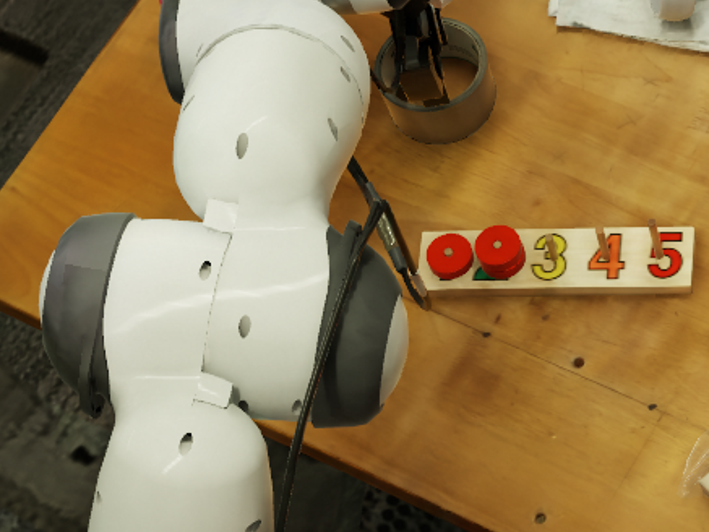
<question>Camera-to-grey tape roll at [468, 44] range?</question>
<answer>2.29 meters</answer>
<question>I'd like the distance from the camera to the wooden number board at [654, 261].</question>
<answer>2.17 meters</answer>
<question>Compute the depth of pixel [549, 396] in camera coordinates.</question>
<answer>2.15 meters</answer>
<question>Camera-to-pixel [322, 240] range?</question>
<answer>1.66 meters</answer>
